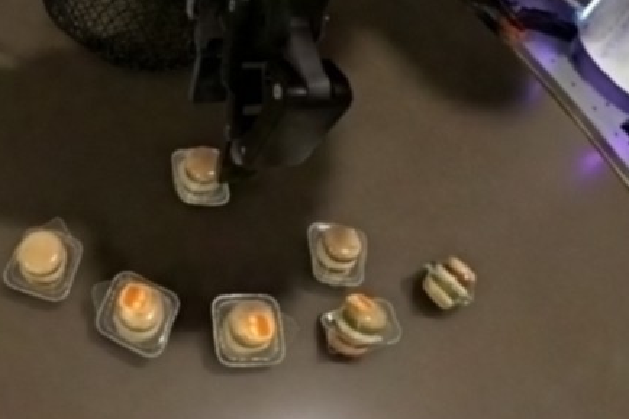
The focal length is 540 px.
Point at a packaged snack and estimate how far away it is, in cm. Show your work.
Position in the image: (200, 187)
Edge pixels: (196, 146), (204, 205)
Size in the image = √((204 - 196)² + (205 - 146)²) = 60 px
Physical size ≈ 3.5 cm
Depth = focal length · physical size / size in the image = 540 · 3.5 / 60 = 31.5 cm
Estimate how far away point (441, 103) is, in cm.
45.6
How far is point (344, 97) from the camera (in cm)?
18.8
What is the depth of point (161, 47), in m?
0.403
